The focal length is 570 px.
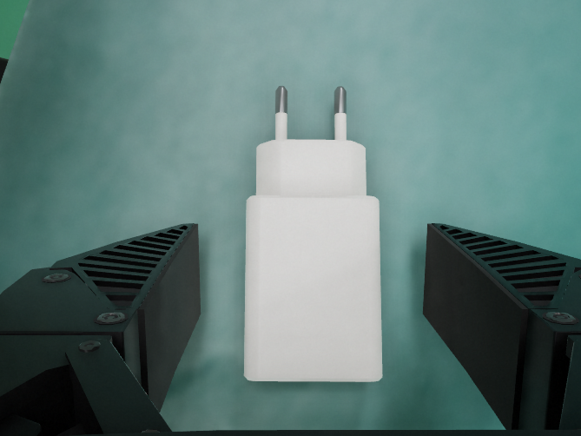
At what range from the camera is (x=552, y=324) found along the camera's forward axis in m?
0.093

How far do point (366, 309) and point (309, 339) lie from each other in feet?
0.058

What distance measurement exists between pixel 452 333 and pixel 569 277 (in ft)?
0.110

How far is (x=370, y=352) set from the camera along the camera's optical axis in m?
0.158

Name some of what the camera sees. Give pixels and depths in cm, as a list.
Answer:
- white charger [297, 226]: 16.2 cm

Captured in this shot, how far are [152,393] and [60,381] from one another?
0.030m

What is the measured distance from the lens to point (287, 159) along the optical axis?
17.1cm

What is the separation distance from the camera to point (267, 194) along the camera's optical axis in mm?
171

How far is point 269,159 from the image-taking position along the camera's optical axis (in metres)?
0.172

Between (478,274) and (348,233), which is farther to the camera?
(348,233)

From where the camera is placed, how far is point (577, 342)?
84 millimetres

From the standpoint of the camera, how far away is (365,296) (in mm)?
160

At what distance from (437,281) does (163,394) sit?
0.077 metres

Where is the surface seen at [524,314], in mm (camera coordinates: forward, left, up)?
(100, -40, -17)

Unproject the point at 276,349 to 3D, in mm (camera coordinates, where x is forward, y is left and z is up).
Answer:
(157, 4, -36)

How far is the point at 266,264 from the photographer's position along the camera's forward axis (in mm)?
161

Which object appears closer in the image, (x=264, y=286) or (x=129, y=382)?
(x=129, y=382)

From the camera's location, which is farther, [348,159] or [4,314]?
[348,159]
